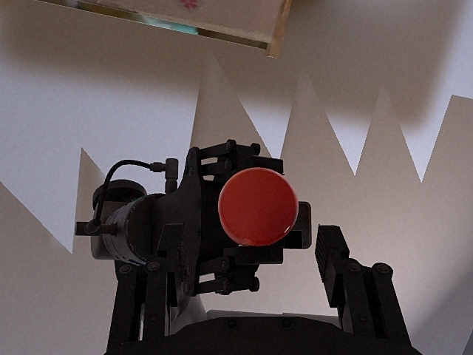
If the end effector wanted to touch the point at (184,322), how should it shift along each of its own axes? Left 3.0 inches / down 13.3 inches / forward 8.9 inches.
How far do I need to slide sideways to line up with the point at (194,158)? Left 1.2 inches.
How far does the point at (189,180) sit to either side of the jaws? Left 1.4 inches.
fingertips to the point at (194,158), forward component along the approach axis only? 3.2 inches.
In gripper-forward terms, how far away is the point at (189,180) from the tips? 3.0 inches.
